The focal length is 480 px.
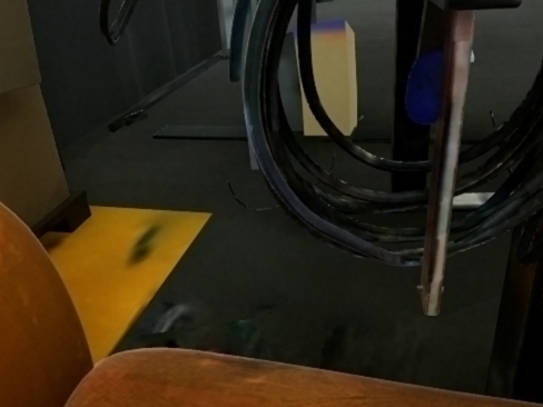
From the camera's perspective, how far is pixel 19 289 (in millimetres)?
297

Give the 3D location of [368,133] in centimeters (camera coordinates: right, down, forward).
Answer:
(35.3, -25.3, 175.4)

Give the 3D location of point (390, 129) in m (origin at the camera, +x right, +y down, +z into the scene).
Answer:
(0.435, -0.272, 1.773)

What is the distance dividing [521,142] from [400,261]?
0.08m

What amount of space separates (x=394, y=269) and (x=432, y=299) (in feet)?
2.99

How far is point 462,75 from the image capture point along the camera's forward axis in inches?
6.26

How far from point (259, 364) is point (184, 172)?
134.1 cm

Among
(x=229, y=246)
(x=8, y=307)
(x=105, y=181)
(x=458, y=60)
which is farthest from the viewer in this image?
(x=105, y=181)

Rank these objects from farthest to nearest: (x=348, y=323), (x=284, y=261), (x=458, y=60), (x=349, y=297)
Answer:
(x=284, y=261) > (x=349, y=297) > (x=348, y=323) > (x=458, y=60)

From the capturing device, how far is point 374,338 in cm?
90.9

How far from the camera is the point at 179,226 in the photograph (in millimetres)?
1331

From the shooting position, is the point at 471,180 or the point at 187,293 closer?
the point at 471,180

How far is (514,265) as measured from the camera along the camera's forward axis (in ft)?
1.13

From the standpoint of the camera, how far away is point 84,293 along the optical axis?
1.11m

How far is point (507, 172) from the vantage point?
1.43 metres

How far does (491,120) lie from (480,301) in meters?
1.05

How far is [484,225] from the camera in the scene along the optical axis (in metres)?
0.22

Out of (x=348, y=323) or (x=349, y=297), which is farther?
(x=349, y=297)

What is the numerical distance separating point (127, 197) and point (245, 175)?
382 mm

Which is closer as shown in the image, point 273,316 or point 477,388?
point 477,388

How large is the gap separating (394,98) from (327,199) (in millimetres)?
914

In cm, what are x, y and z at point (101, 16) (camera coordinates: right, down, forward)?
(-13.4, -14.8, 37.6)

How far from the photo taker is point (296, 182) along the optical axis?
221 millimetres
